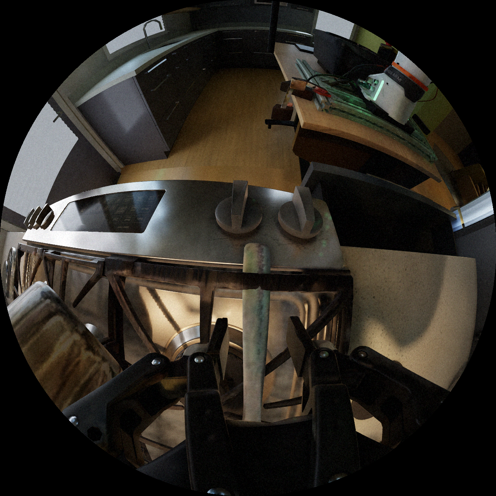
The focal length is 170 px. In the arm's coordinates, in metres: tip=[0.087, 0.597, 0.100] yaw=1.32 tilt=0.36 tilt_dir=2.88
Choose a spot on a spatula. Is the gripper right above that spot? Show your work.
Spatula: at (254, 326)
Where the gripper would land: (255, 320)
Error right in the picture ≈ -0.002 m
Error up in the picture ≈ -0.006 m
Picture right, in the arm's axes = (cos(yaw), sin(yaw)) = (cos(1.32), sin(1.32)) = (0.248, 0.969)
Picture up, in the arm's axes = (-sin(yaw), cos(yaw)) = (-0.969, 0.248)
Move = error right · picture right + error up · picture up = -0.002 · (0.248, 0.969) + (-0.006) · (-0.969, 0.248) = (0.005, -0.003) m
Goal = tip + move = (0.087, 0.597) + (0.005, -0.003) = (0.092, 0.594) m
Length of the move = √(0.005² + (-0.003)²) = 0.006 m
Lined up (within 0.02 m)? 0.006 < 0.02, so yes
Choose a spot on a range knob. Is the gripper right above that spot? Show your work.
Range knob: at (240, 219)
Where the gripper would land: (255, 320)
Error right in the picture ≈ -0.014 m
Error up in the picture ≈ 0.089 m
Picture right, in the arm's axes = (cos(yaw), sin(yaw)) = (cos(1.32), sin(1.32)) = (0.248, 0.969)
Picture up, in the arm's axes = (-sin(yaw), cos(yaw)) = (-0.969, 0.248)
Move = error right · picture right + error up · picture up = -0.014 · (0.248, 0.969) + 0.089 · (-0.969, 0.248) = (-0.090, 0.009) m
Goal = tip + move = (0.087, 0.597) + (-0.090, 0.009) = (-0.003, 0.606) m
Length of the move = √((-0.090)² + 0.009²) = 0.090 m
Lined up (within 0.02 m)? 0.090 ≥ 0.02, so no
